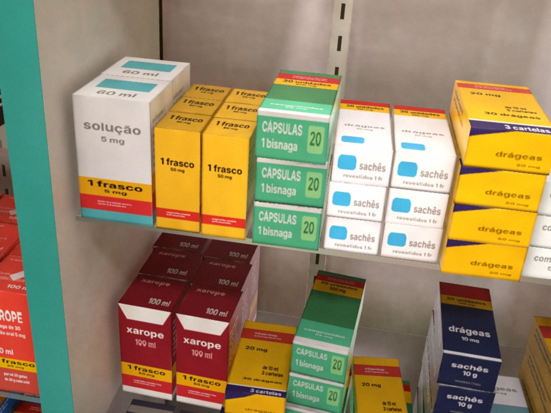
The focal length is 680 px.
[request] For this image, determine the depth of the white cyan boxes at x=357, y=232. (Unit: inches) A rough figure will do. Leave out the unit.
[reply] 21
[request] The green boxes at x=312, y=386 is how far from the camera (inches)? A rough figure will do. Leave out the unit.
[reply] 24
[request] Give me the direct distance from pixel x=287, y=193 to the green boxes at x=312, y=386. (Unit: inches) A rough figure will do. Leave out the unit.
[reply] 8
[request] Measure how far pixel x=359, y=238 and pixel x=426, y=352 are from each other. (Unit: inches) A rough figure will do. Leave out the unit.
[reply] 8
